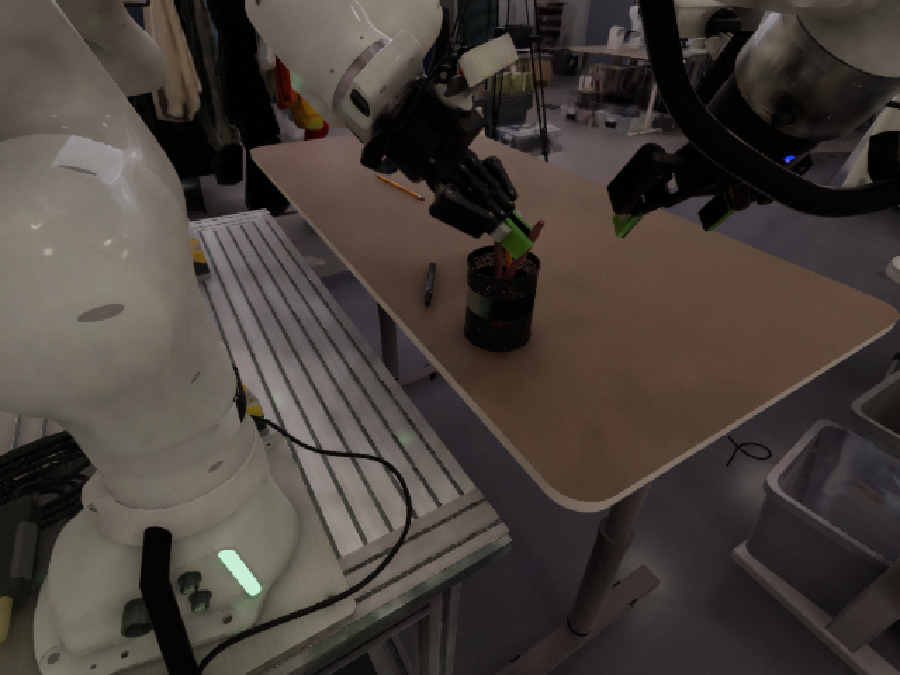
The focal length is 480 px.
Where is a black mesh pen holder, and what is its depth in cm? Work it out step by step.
Location: (484, 279)
Edges: (467, 294), (534, 304)
Apparent size = sqrt((534 - 467)**2 + (304 - 294)**2) = 68 px
Actual size ~ 7.7 cm
Depth = focal length * actual size / apparent size = 480 * 7.7 / 68 = 54.4 cm
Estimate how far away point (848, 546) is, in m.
1.015
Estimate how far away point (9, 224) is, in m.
0.179
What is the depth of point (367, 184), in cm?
100.7
